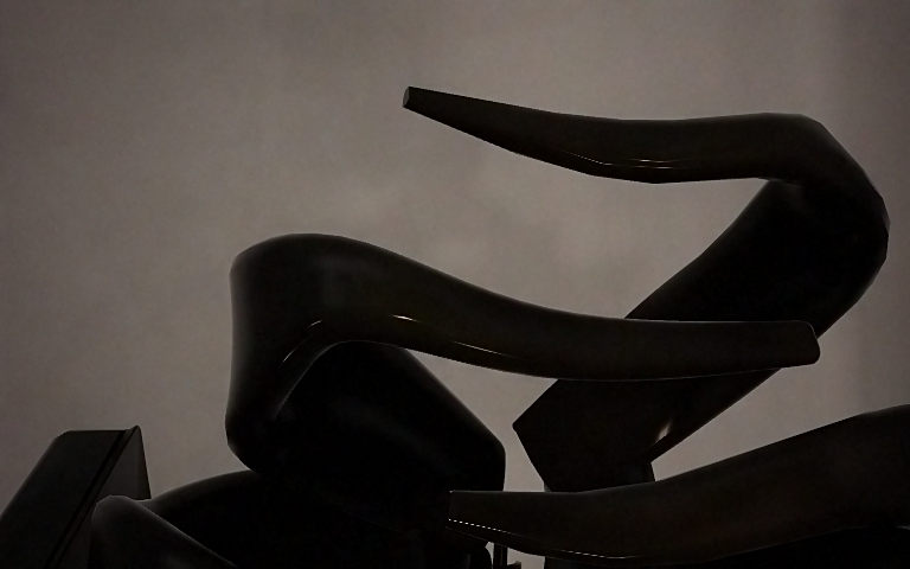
claw alignment to the surface at 78,116	Left: 79 mm and up: 9 mm
Cam-frame end effector up/down to face the surface at 29,39	Up
the surface at 29,39 horizontal side vs hand	Left
gripper tip distance to the surface at 777,432	167 mm
fingertip plane to the surface at 29,39	100 mm
